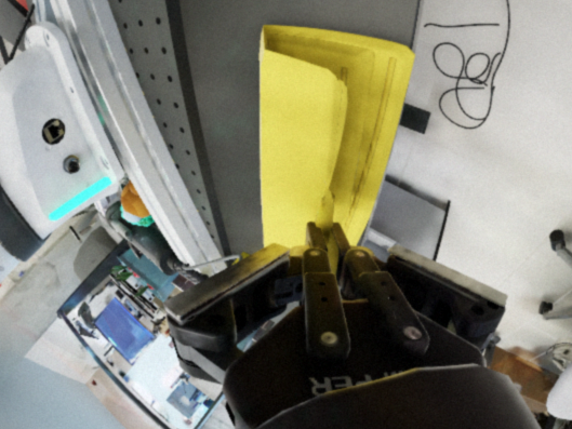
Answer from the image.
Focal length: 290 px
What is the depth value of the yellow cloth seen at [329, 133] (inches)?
5.2 in
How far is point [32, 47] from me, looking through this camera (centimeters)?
16.7 cm
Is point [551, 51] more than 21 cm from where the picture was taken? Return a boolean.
true
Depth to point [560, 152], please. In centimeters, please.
58.0 cm
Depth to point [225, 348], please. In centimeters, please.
8.3 cm
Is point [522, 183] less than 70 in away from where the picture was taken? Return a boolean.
true
